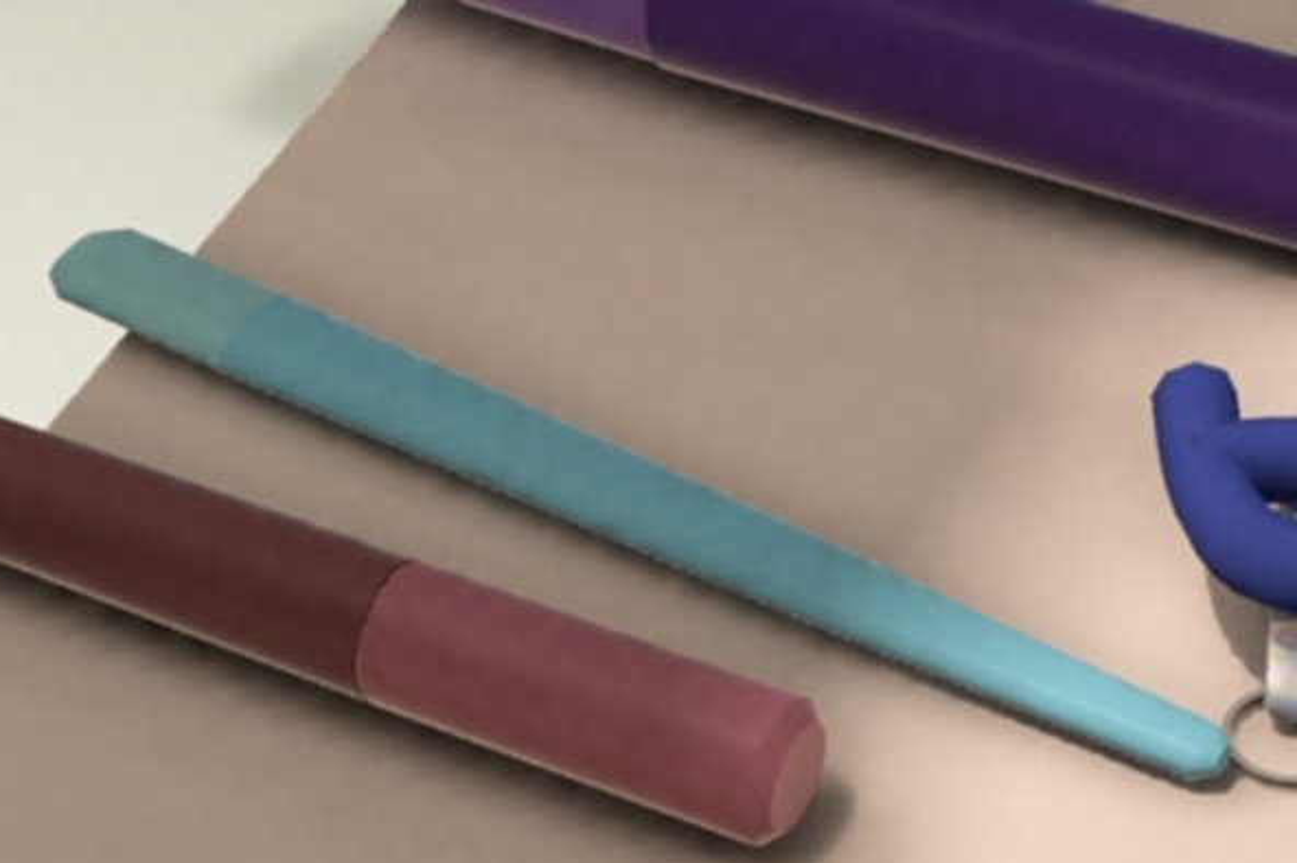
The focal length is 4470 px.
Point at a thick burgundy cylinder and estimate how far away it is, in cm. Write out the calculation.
Position in the image: (439, 662)
Edges: (368, 618), (817, 784)
Span in pixels = √((817 - 368)² + (784 - 618)²) = 479 px
True span ≈ 4.4 cm
Depth = focal length × true span / span in pixels = 4470 × 4.4 / 479 = 41.1 cm
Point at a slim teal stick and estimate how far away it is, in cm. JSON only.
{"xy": [290, 340], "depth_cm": 44.7}
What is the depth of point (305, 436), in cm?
44.4
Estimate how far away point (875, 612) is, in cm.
41.4
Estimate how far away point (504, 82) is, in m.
0.483
